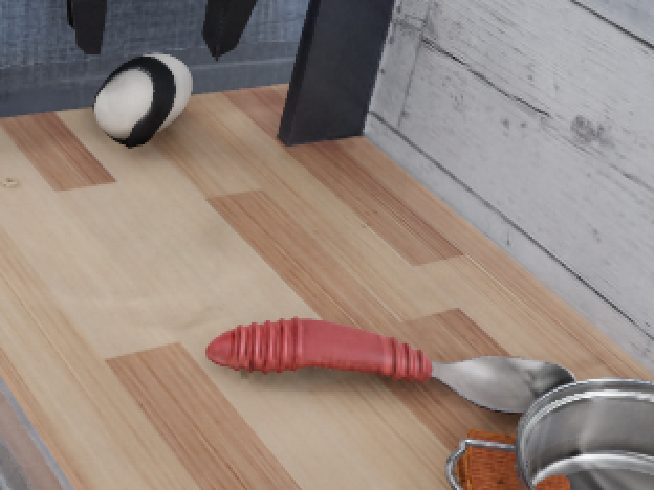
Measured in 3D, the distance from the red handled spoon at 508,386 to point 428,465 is 6.0 cm.
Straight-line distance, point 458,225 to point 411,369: 13.5 cm.
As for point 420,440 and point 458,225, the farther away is point 458,225.
